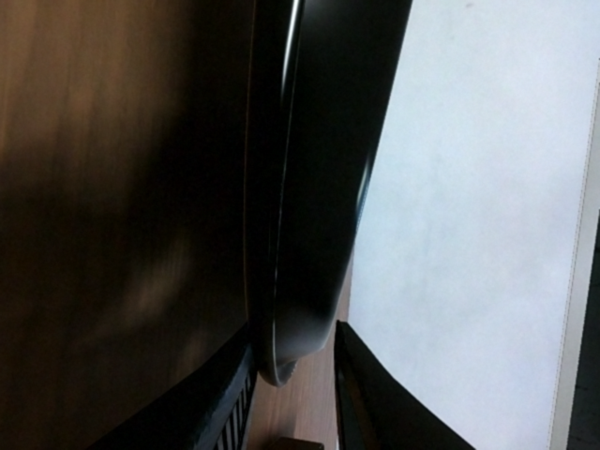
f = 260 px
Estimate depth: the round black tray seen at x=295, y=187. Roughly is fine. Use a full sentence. In this image, the depth of the round black tray seen at x=295, y=187 is roughly 2 inches.
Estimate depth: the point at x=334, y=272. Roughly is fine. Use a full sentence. In this image, the depth of the point at x=334, y=272 is roughly 3 inches.
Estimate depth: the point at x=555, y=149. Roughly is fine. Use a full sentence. In this image, the depth of the point at x=555, y=149 is roughly 17 inches.
